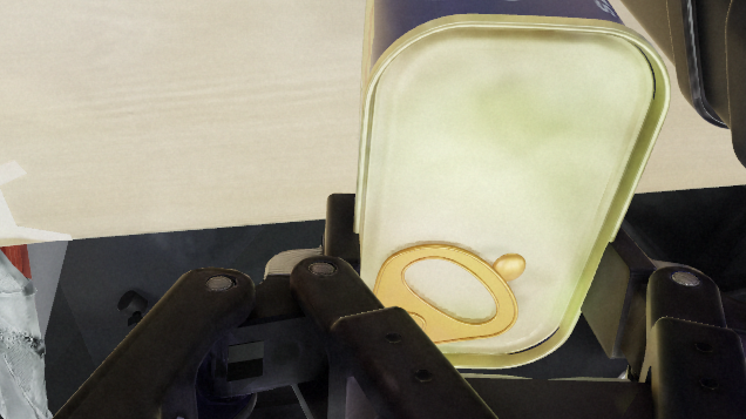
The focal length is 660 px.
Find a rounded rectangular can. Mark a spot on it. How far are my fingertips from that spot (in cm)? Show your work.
Where the fingertips would meet: at (459, 226), depth ≈ 17.3 cm
Rounded rectangular can: at (522, 211), depth ≈ 14.2 cm
Ahead = object depth − fingertip depth = 14.2 − 17.3 = -3.1 cm
Right of the fingertips ≈ 0.9 cm
Down from the fingertips ≈ -0.4 cm
Distance = √(ahead² + right² + down²) = √((-3.1)² + 0.9² + (-0.4)²) = 3.3 cm
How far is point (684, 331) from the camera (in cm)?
10.0
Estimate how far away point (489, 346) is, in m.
0.17
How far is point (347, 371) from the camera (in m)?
0.10
